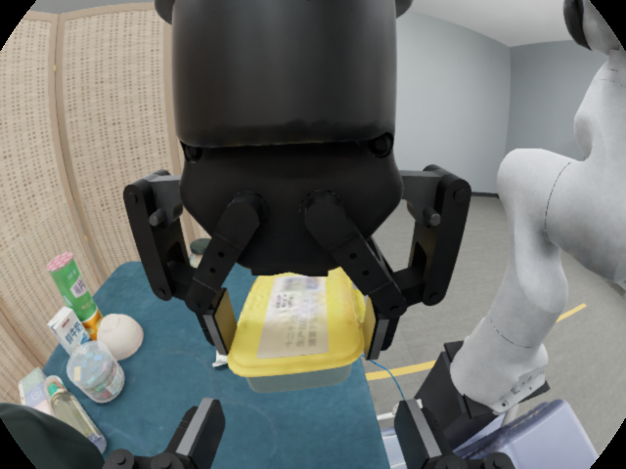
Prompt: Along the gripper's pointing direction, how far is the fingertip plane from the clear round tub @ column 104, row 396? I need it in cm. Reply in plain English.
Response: In the gripper's forward direction, the gap from the tips to the clear round tub @ column 104, row 396 measures 12.4 cm.

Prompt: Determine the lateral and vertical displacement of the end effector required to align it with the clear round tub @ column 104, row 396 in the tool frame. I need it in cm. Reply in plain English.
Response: Getting the TCP in line with the clear round tub @ column 104, row 396 takes 35.7 cm to the left and 21.3 cm down.

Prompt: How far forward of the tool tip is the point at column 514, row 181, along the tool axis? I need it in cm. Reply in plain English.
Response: Ignoring sideways offset, the point at column 514, row 181 is ahead of the fingertips along the approach axis by 16.4 cm.

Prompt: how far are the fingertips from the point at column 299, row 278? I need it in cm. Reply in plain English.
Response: The straight-line distance between the gripper tips and the point at column 299, row 278 is 9.4 cm.

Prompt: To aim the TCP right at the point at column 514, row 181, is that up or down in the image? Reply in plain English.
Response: In image space, the end effector points at the point at column 514, row 181 after moving up.

